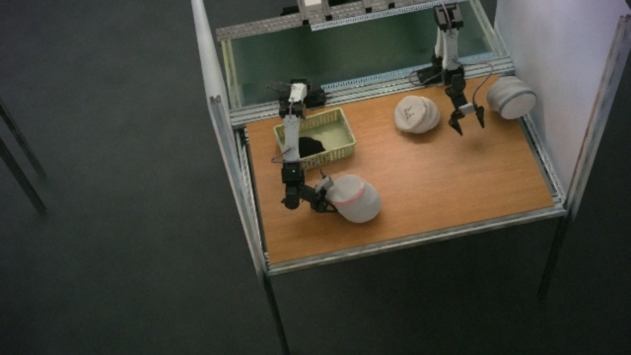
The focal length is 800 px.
In camera coordinates, the point at x=170, y=89 has a depth of 461 cm.
The distance between the lens and the light green plastic basket located at x=340, y=136 is 332 cm.
Seen from the camera, the white laundry bag located at x=406, y=113 lies at a depth of 328 cm.
Along the viewing axis, the point at x=288, y=282 lies beyond the point at x=313, y=212 by 69 cm.
